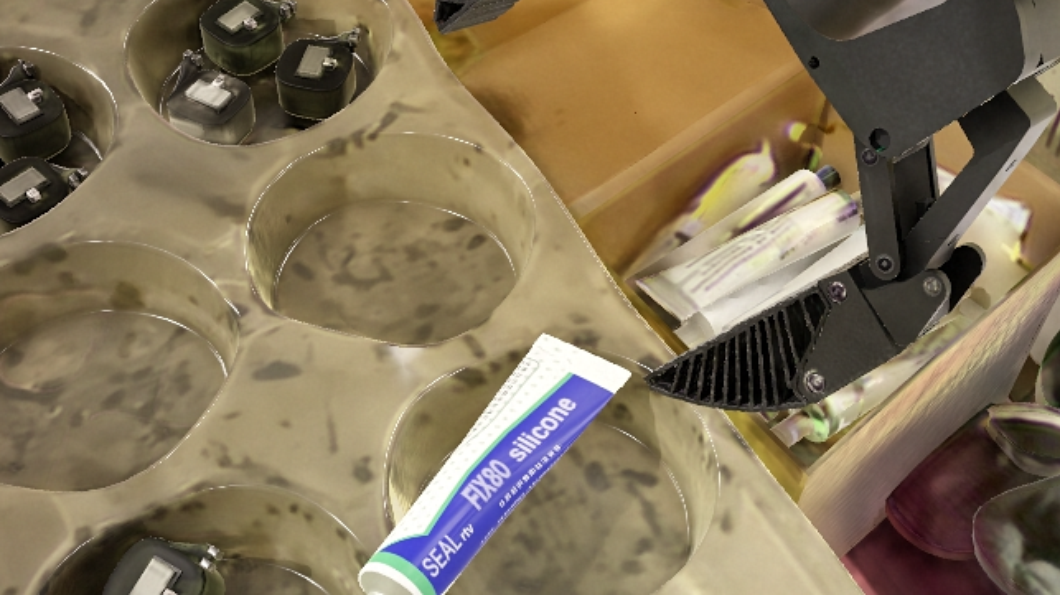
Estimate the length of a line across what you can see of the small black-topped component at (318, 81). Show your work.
Physical size ≈ 3.4 cm
Opposite edges: (318, 39), (318, 119)
Apparent size = 119 − 39 = 80 px
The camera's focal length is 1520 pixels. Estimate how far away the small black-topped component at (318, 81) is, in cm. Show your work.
Depth = focal length × physical size / apparent size = 1520 × 3.4 / 80 = 64.6 cm
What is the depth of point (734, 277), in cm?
72.4
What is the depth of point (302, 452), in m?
0.49
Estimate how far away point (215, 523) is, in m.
0.49
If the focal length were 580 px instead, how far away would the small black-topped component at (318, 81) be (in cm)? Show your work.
Depth = focal length × physical size / apparent size = 580 × 3.4 / 80 = 24.6 cm
